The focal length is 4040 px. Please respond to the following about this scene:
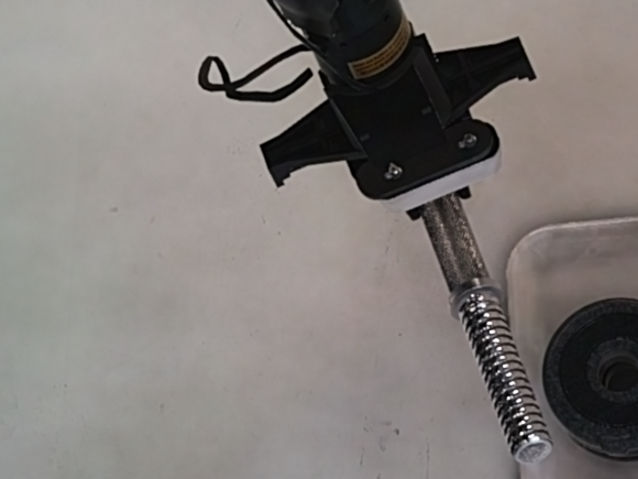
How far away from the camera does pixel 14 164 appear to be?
256.1 centimetres

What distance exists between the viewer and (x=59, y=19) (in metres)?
2.588

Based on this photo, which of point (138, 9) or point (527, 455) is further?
point (138, 9)

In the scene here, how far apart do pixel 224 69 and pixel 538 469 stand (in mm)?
338

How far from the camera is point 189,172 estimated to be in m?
2.544

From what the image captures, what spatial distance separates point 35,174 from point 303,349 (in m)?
0.210

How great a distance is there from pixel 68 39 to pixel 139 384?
0.776 feet

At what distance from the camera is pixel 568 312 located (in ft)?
8.128

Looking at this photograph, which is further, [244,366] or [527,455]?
[244,366]

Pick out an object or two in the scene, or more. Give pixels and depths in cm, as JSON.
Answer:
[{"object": "silver dumbbell bar", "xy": [452, 231], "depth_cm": 236.1}]

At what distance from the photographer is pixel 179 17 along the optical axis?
8.457 feet

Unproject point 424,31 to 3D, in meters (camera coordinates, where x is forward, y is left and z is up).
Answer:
(2.552, -0.066, 0.131)

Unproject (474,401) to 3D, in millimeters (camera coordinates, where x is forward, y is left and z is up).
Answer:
(2472, -95, -99)

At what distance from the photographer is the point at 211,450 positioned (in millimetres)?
2485

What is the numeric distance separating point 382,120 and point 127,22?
35.7 centimetres

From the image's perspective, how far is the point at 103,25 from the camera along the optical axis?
2.583m

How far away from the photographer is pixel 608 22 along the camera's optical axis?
2538mm
